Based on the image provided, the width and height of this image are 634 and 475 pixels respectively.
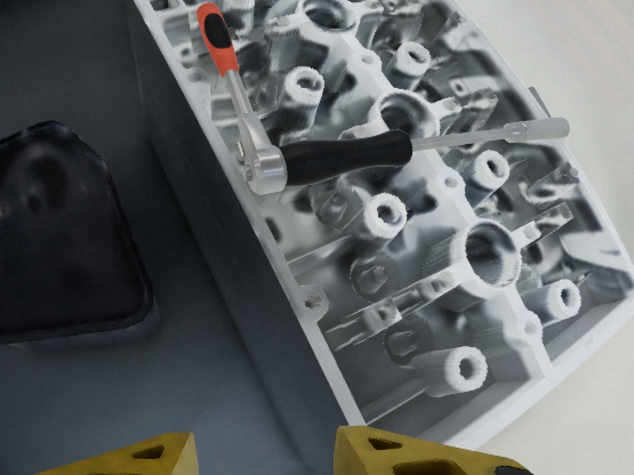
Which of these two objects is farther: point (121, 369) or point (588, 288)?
point (121, 369)

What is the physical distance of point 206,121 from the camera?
23.1cm

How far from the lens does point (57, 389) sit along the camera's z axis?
0.32 meters

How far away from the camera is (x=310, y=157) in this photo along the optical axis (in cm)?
21.4

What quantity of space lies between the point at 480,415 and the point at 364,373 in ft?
0.22

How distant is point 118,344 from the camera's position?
1.150 feet

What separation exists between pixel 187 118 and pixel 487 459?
0.23 m

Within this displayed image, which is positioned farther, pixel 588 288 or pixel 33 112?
pixel 33 112

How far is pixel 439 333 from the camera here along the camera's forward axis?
266mm

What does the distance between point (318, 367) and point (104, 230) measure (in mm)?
184

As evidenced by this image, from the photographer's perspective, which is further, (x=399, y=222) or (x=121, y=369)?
(x=121, y=369)

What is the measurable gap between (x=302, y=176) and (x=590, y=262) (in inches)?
8.74

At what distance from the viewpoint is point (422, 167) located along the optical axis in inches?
10.39

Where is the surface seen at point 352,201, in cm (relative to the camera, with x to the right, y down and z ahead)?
(2.2, -2.2, 29.2)

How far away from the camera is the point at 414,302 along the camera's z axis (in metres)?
0.24

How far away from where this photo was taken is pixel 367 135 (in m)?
0.25

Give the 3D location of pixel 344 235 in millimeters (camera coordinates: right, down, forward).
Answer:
(16, -1, 271)
